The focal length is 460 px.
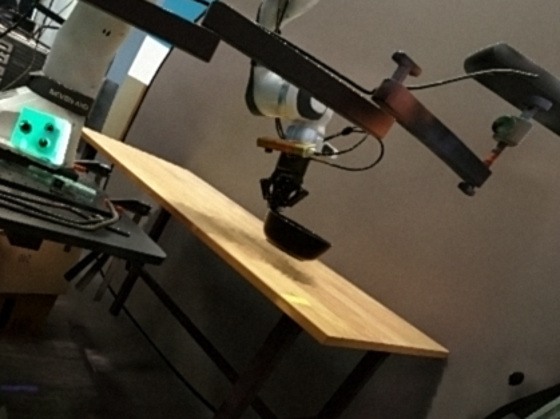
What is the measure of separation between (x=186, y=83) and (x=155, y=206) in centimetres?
56.4

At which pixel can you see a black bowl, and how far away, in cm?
(277, 227), 110.8 cm

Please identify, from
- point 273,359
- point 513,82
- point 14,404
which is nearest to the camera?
point 513,82

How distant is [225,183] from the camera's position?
74.47 inches

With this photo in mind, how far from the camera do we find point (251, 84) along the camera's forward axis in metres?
1.161

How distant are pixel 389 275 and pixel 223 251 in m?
0.629

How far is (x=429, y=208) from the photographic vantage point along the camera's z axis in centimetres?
145.6

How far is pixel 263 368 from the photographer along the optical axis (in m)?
0.929

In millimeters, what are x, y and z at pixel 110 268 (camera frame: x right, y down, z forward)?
(-375, 132, 938)

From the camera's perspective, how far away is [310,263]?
144.2cm

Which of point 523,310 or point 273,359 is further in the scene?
point 523,310

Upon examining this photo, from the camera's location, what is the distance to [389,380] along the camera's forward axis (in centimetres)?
138.4

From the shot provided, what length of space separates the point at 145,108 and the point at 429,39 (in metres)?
1.216

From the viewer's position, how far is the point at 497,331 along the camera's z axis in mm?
1284

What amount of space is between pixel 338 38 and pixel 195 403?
141.0 cm

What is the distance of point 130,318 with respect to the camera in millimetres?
2016

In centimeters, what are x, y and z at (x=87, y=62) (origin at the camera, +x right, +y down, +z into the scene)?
(-34.5, -26.3, 77.7)
